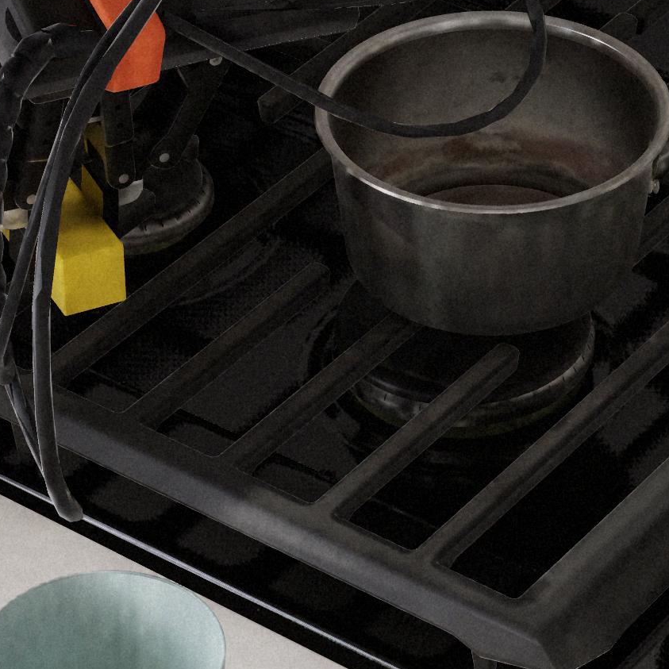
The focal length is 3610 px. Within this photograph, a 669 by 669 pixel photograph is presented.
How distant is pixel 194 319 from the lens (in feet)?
5.51

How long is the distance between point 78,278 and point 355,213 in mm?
146

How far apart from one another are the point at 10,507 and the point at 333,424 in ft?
0.54

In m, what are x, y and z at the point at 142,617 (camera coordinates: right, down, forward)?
(-0.069, 0.102, 1.306)

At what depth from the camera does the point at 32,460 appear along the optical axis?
5.101 ft

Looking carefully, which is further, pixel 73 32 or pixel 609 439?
pixel 609 439

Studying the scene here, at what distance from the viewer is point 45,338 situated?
108.5 cm

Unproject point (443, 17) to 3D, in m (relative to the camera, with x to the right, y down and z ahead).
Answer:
(0.048, -0.141, 1.608)

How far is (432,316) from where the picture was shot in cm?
154.7

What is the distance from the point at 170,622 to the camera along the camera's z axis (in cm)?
130.1

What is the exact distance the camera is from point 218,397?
1.63m

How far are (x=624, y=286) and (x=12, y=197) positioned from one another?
14.19 inches

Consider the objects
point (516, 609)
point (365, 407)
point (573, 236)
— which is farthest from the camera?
point (365, 407)

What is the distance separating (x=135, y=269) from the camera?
1.71 meters

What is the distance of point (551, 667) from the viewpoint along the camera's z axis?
1.40m

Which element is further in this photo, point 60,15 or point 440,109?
point 440,109

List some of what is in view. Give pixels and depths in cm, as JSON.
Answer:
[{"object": "grate", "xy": [563, 603], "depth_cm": 141.8}]
